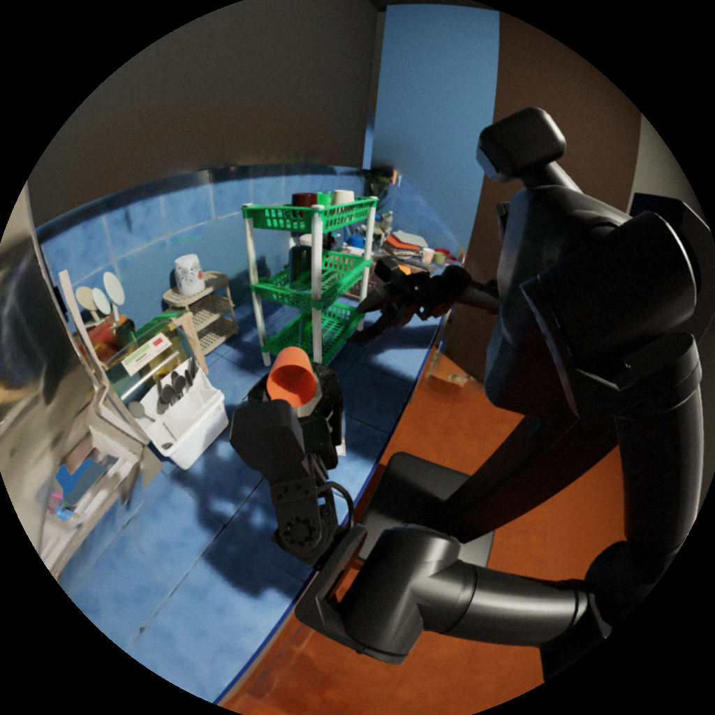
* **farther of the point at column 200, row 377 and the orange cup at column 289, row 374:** the point at column 200, row 377
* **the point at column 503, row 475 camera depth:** 52.5 cm
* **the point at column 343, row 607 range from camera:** 13.7 cm
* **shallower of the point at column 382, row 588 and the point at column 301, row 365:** the point at column 382, row 588
